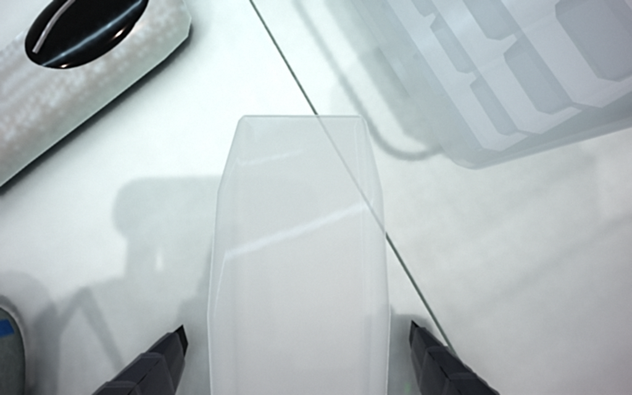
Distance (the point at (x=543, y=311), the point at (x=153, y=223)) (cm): 17.6
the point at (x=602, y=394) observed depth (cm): 11.2
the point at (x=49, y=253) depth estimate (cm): 11.5
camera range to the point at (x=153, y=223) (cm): 11.8
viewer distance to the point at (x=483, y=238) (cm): 12.0
